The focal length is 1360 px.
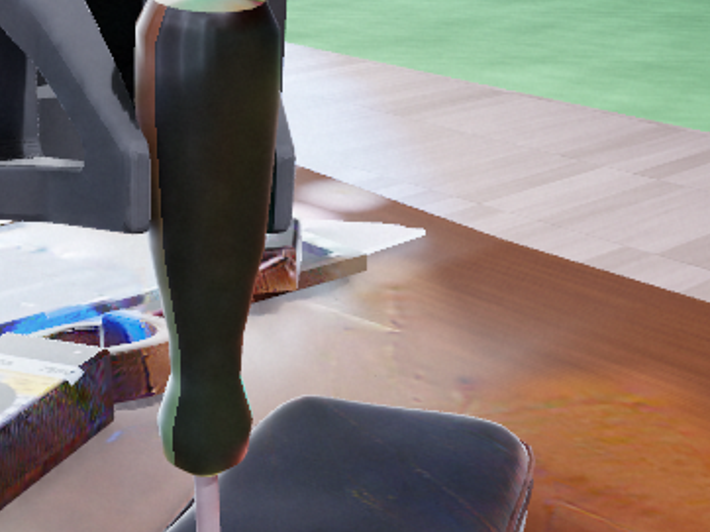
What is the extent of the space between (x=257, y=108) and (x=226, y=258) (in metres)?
0.024

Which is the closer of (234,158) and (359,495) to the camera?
(234,158)

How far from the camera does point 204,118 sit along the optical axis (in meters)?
0.194

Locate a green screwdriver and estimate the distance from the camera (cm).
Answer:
(222,201), 20.1 cm

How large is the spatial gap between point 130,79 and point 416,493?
0.295 metres

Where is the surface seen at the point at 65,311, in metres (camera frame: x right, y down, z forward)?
(-0.161, 0.025, 0.761)

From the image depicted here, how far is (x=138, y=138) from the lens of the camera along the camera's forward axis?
0.654 ft

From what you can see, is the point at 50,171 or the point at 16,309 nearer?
the point at 50,171

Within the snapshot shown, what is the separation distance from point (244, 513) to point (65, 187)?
1.042 feet

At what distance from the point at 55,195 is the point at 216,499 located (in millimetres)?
58

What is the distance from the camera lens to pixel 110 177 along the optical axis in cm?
20.4

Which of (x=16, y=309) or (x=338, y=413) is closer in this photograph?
(x=338, y=413)

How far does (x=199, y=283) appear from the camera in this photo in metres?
0.208

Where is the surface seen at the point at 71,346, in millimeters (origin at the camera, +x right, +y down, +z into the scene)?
(-139, 40, 673)

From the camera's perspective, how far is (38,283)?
0.802 m

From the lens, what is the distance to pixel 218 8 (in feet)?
0.625

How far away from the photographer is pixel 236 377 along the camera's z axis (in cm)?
22.2

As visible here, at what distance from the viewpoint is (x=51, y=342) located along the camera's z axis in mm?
677
